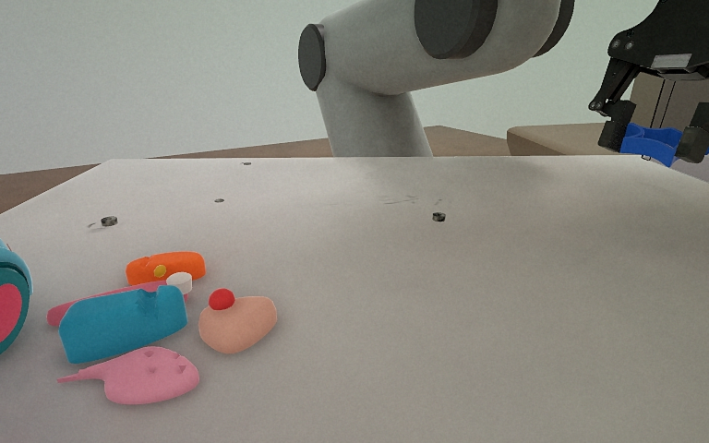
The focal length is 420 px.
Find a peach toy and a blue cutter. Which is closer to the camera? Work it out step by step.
Peach toy: at (238, 317), depth ≈ 18.7 cm
Blue cutter: at (651, 143), depth ≈ 26.6 cm
Depths: 18.7 < 26.6
Closer to the camera: peach toy
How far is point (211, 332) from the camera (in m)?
0.186
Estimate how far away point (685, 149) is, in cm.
24.7
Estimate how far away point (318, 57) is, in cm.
69.9
